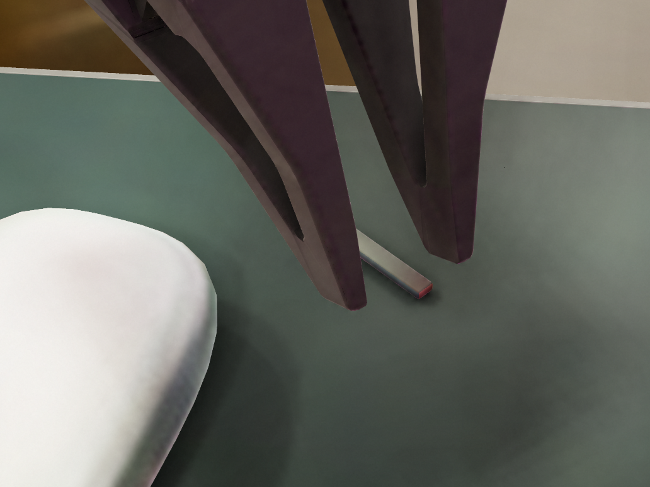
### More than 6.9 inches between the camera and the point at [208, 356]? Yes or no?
Yes

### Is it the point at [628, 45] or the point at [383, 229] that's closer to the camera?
The point at [383, 229]

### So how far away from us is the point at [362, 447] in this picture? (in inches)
14.4 inches

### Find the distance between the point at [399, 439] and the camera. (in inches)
14.4 inches

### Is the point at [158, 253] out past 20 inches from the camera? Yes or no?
No

